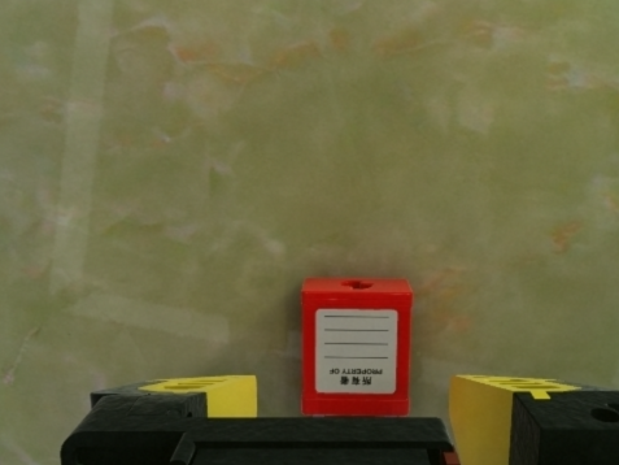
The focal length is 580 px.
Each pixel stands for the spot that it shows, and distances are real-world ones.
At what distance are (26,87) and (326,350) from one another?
141 mm

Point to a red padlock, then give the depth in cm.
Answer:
(353,372), 19.9 cm

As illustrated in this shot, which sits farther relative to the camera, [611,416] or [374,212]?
[374,212]

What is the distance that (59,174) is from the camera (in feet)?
0.703

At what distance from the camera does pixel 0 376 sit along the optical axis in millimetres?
229

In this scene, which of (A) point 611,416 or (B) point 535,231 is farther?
(B) point 535,231

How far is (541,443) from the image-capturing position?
0.112m

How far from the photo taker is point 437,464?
10.9 centimetres

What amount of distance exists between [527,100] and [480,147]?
2.3 centimetres

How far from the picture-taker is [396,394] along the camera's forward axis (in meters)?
0.199

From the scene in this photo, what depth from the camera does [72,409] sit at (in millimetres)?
230

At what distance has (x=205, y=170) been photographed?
0.211 meters

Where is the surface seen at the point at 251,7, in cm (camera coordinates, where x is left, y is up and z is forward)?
(2.0, 7.8, 20.0)

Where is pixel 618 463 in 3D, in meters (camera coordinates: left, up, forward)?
(-0.062, -0.046, 0.112)

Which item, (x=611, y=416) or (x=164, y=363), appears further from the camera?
(x=164, y=363)

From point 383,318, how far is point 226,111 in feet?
0.300

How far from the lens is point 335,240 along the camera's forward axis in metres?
0.212

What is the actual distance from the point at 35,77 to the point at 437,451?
0.605 feet
